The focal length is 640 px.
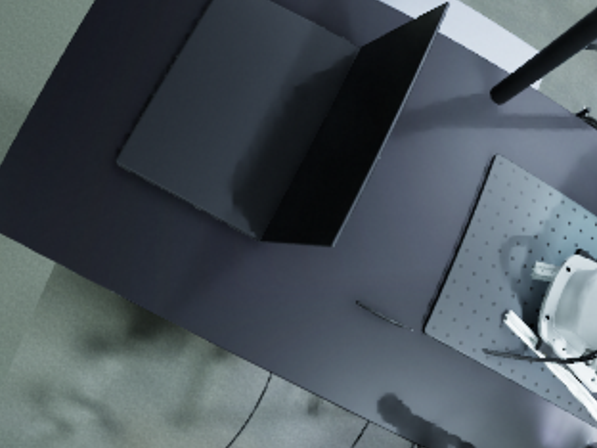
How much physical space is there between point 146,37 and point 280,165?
284 mm

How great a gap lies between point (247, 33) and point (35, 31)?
41.38 inches

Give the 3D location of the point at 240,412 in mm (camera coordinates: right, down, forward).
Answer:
(-147, 503, 1658)

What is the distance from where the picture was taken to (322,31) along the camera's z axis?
3.132ft

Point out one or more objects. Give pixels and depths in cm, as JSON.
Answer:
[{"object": "laptop", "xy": [221, 125], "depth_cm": 90.8}]

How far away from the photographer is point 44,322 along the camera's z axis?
1.592 meters

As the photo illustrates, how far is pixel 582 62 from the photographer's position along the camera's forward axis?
200.9 cm

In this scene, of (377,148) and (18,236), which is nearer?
(377,148)

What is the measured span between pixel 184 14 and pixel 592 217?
0.729 m

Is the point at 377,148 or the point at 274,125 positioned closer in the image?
the point at 377,148

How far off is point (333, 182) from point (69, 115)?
41.1 centimetres

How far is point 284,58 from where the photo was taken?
938mm

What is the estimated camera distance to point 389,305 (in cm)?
93.3

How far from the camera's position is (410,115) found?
97.9 cm

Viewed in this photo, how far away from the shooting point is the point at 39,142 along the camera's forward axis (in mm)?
878

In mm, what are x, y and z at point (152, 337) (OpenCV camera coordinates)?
(-384, 302, 1641)

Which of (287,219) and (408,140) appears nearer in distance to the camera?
(287,219)

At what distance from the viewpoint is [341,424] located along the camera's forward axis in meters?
1.705
